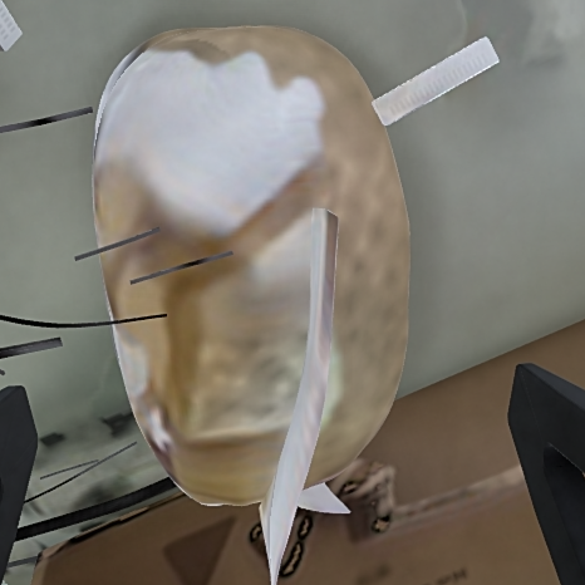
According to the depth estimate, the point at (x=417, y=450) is 25 cm from the camera.
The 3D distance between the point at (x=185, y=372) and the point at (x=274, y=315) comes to 3 cm.
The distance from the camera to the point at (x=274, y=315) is 18 cm.
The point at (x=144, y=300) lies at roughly 18 cm from the camera.
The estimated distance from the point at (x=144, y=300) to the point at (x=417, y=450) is 13 cm.
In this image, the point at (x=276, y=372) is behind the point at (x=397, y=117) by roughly 5 cm.
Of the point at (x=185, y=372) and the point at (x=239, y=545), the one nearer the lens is the point at (x=185, y=372).
